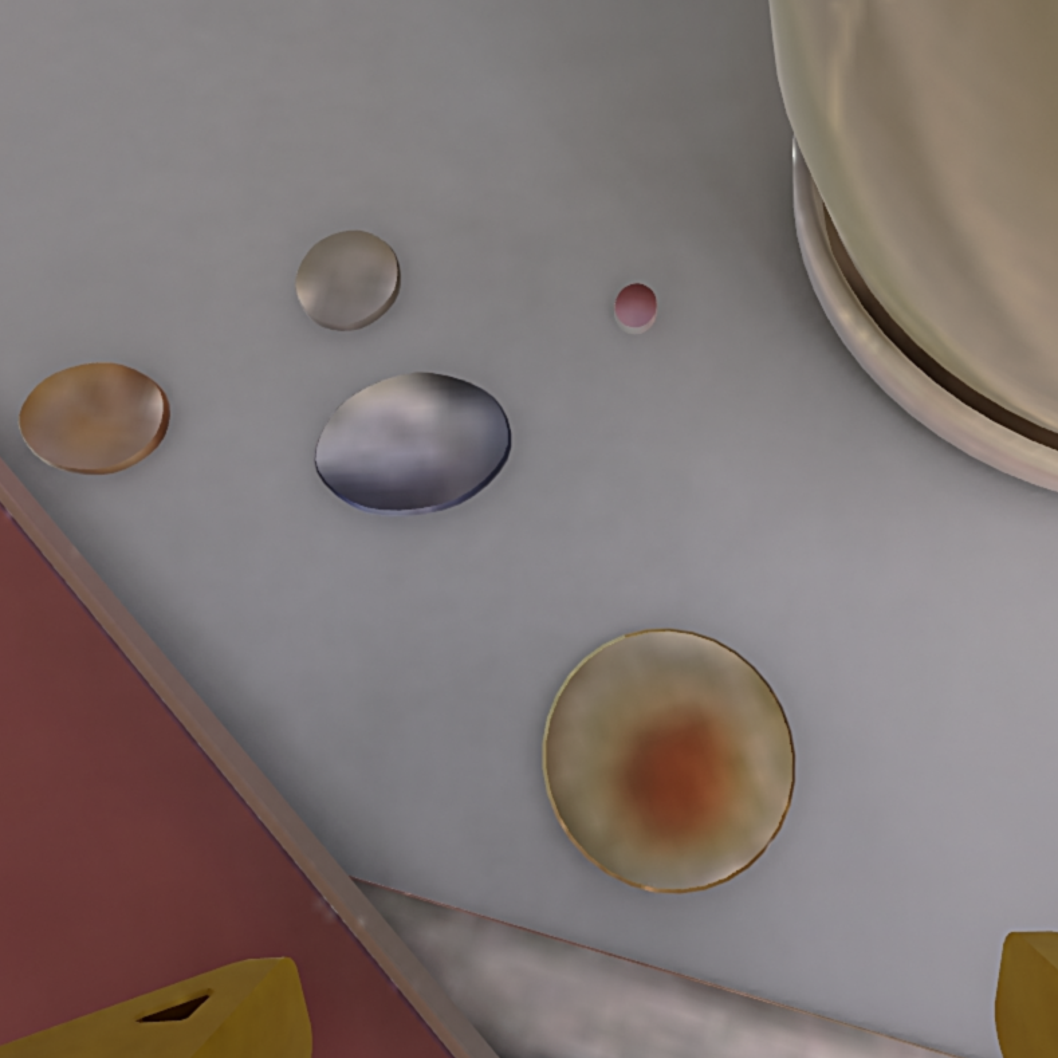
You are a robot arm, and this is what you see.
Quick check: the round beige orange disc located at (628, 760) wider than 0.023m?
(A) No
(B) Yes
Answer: B
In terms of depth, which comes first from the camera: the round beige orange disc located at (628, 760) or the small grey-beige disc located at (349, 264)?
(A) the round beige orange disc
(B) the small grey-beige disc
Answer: A
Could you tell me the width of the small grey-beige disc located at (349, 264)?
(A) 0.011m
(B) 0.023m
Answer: B
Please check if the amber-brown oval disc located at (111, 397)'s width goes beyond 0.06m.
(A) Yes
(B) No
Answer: B
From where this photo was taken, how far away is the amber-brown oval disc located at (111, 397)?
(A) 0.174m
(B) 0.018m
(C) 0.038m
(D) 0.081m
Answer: A
